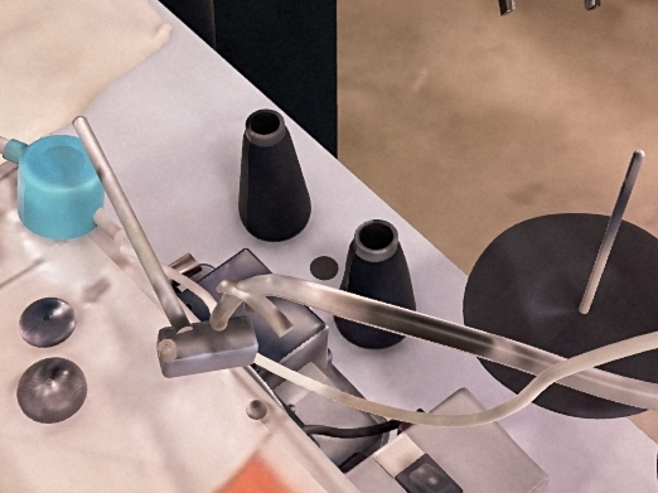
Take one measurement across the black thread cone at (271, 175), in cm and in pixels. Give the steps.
True size ≈ 4.8 cm
Edge pixels: (239, 175), (303, 175)
Apparent size = 303 - 239 = 64 px
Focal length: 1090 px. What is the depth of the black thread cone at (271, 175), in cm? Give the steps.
Depth = focal length × true size / apparent size = 1090 × 4.8 / 64 = 81.8 cm
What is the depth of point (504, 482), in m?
0.508
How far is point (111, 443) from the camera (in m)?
0.470
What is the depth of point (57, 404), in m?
0.472
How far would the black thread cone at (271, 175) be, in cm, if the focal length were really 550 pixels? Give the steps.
Depth = focal length × true size / apparent size = 550 × 4.8 / 64 = 41.2 cm
